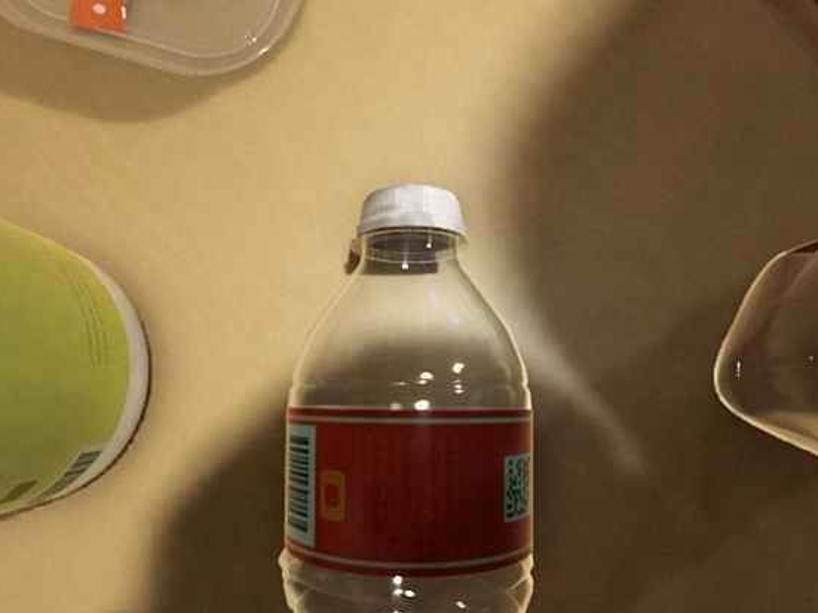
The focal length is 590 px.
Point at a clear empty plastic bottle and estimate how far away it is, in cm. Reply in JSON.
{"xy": [429, 440], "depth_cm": 12.8}
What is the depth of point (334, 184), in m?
0.197
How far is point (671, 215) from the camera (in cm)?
19.4
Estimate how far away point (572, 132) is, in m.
0.196
